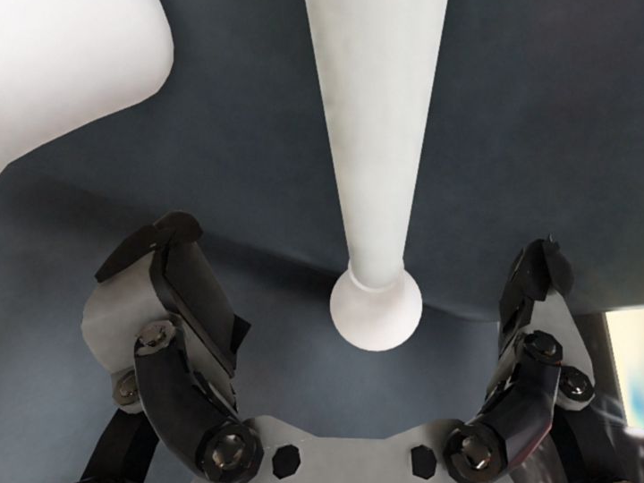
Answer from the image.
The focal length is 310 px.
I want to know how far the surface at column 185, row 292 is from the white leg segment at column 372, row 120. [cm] 6.9 cm
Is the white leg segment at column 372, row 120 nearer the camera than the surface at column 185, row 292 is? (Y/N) Y
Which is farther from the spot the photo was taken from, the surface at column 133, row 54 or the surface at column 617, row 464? the surface at column 133, row 54
